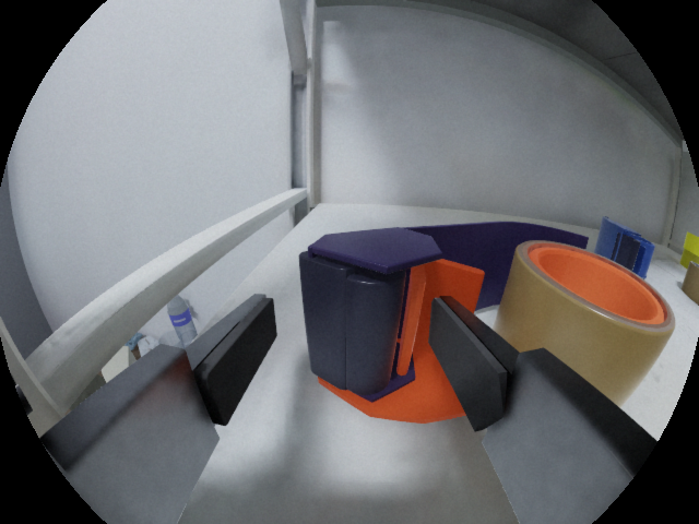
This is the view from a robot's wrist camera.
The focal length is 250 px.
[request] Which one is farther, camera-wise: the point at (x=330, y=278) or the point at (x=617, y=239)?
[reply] point at (x=617, y=239)
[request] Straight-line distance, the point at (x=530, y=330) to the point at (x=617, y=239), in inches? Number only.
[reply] 9.8
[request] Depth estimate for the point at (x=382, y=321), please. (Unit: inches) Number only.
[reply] 2.6
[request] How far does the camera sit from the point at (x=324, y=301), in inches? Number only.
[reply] 2.8
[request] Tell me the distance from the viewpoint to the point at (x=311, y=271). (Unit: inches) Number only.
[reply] 2.7
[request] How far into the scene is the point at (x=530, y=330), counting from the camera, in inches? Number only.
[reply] 2.6
